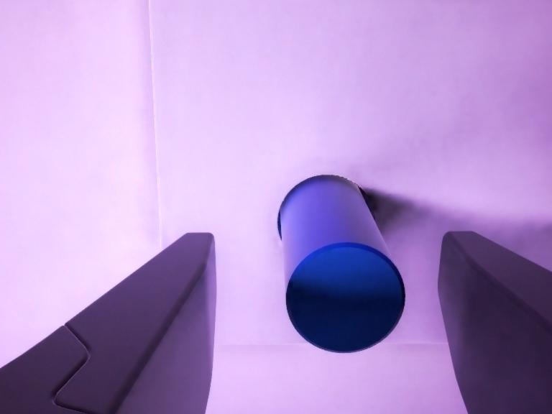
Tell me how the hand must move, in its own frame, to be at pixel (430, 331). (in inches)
0.9 inches to the right, 1.0 inches down and 0.8 inches forward in the gripper frame.
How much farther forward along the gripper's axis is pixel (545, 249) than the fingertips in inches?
Something like 0.9 inches.
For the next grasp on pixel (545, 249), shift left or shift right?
Hmm, right.
